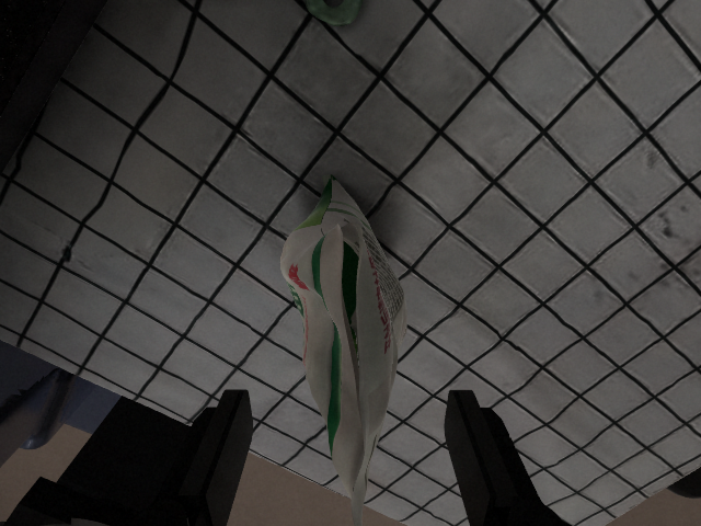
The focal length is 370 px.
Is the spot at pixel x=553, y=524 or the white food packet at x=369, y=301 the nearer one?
The spot at pixel x=553, y=524 is closest.
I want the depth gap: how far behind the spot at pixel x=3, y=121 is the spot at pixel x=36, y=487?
My estimate is 15.2 centimeters.
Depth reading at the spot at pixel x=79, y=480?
Approximately 36.3 centimeters.
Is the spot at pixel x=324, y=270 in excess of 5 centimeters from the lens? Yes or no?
yes
